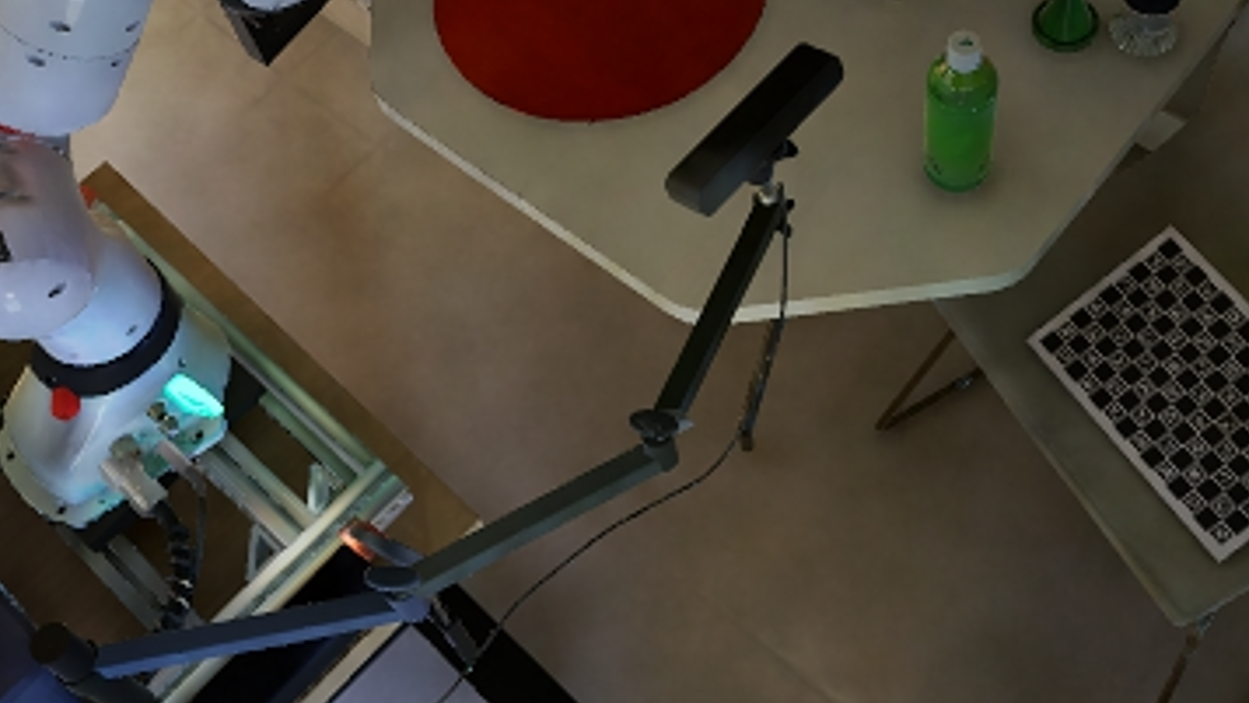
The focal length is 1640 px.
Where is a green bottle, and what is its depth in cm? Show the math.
Location: (949, 113)
Edge pixels: (924, 118), (993, 124)
Apparent size = √((993 - 924)² + (124 - 118)²) = 69 px
Physical size ≈ 6.3 cm
Distance from the camera = focal length × physical size / apparent size = 1640 × 6.3 / 69 = 149.7 cm
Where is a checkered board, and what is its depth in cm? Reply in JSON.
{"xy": [1215, 449], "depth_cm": 166.9}
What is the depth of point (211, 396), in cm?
150.6
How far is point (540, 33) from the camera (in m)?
1.78
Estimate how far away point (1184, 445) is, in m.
1.68
